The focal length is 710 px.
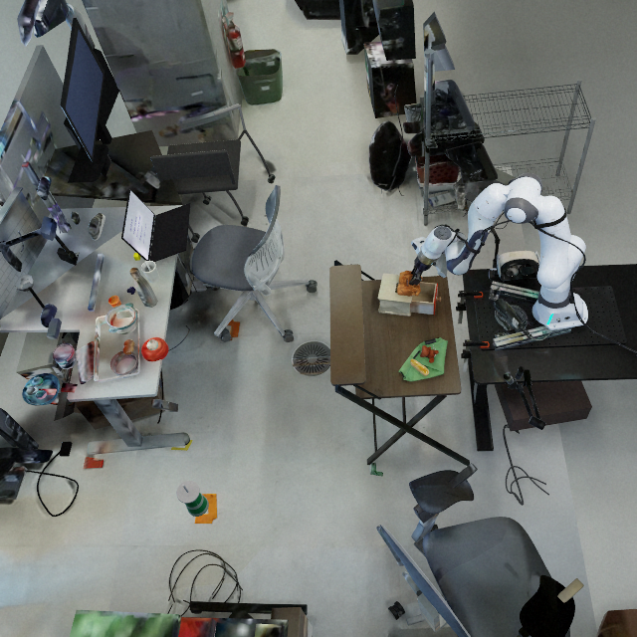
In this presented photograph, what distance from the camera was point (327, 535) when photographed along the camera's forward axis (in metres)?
3.434

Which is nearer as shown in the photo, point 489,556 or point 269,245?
point 489,556

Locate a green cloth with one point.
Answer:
[410, 370]

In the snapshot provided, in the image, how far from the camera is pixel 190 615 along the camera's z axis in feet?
10.783

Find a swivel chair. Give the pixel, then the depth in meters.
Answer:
[242, 253], 3.907 meters

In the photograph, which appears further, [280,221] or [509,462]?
[280,221]

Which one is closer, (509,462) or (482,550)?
(482,550)

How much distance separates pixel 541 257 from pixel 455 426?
126.3 centimetres

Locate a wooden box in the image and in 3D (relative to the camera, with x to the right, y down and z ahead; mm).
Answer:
(429, 297), at (511, -99, 3282)

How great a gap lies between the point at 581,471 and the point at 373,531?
106.4 cm

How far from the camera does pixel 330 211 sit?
15.197 feet

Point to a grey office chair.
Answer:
(490, 590)

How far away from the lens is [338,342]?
120.63 inches

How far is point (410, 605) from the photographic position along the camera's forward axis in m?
3.219

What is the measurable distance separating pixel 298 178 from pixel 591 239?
75.68 inches

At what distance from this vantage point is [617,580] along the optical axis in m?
3.194

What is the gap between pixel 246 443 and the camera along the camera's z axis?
3.753 m

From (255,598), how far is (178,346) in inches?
59.22

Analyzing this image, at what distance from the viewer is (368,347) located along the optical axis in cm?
318.2

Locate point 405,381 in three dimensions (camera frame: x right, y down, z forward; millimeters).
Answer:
(374, 272, 3064)

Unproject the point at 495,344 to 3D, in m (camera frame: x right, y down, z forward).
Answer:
(0.744, 0.111, 3.003)
